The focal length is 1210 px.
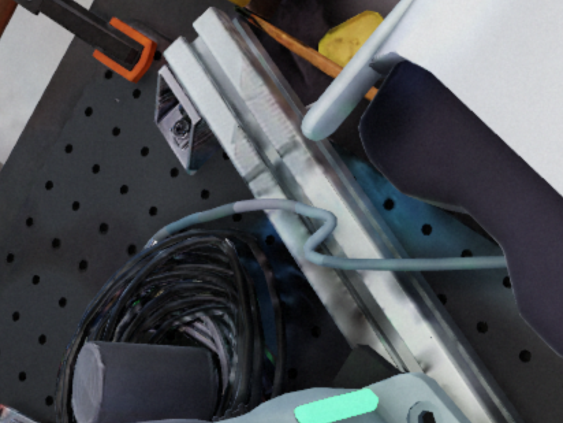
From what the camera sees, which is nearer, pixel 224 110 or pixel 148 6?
pixel 224 110

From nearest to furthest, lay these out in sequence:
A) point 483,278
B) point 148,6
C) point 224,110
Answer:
point 483,278, point 224,110, point 148,6

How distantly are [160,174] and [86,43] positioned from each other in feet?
0.32

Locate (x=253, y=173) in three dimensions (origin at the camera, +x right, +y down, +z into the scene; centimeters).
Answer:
(-1.4, -1.9, 61.7)

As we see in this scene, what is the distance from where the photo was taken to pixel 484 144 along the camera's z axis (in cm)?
51.4

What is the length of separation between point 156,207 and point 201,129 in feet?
0.23

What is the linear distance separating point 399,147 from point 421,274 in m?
0.09

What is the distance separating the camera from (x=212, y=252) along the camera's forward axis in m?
0.64

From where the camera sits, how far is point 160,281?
0.65 meters

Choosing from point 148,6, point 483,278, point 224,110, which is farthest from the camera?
point 148,6

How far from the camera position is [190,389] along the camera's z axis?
0.62 metres

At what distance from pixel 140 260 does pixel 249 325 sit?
3.73 inches

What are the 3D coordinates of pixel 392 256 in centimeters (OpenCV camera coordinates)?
(5.4, 2.2, 58.5)

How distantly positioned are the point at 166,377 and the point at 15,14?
1.31 meters

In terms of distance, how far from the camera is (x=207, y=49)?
65.7 cm

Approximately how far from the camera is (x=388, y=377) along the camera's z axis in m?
0.55

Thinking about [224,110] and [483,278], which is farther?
[224,110]

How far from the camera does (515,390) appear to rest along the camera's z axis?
22.69 inches

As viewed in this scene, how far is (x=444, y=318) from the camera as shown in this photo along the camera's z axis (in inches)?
22.90

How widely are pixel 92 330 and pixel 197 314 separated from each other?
0.07 metres

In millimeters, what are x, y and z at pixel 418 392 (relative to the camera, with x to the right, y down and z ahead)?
(60, 79, 534)

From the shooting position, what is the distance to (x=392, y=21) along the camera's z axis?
1.762ft
